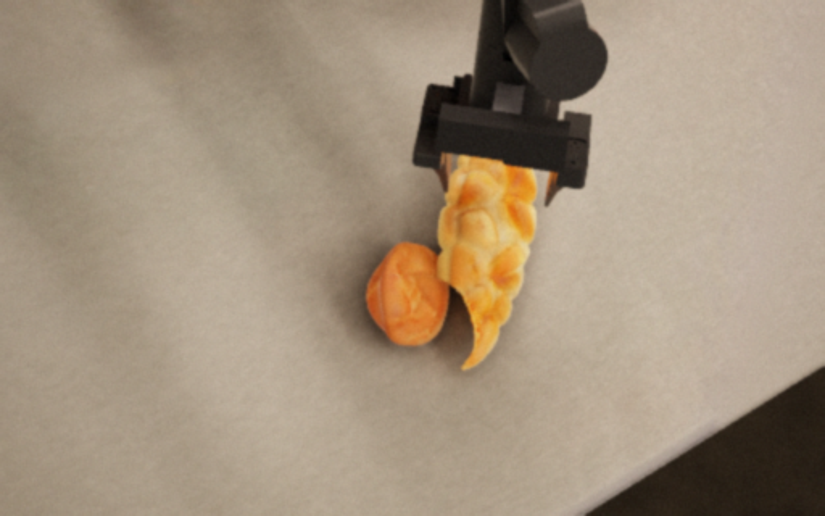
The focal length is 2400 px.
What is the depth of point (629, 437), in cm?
186.4
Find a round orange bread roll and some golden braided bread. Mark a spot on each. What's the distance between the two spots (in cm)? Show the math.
Round orange bread roll: at (413, 270), depth ≈ 184.3 cm
Golden braided bread: at (493, 273), depth ≈ 184.9 cm
Gap across the image ≈ 6.2 cm
Depth gap = 184.9 − 184.3 = 0.6 cm
Straight-line distance = √(gap across the image² + depth gap²) = √(6.2² + 0.6²) = 6.2 cm
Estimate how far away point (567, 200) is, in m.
1.91
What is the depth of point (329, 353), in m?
1.86
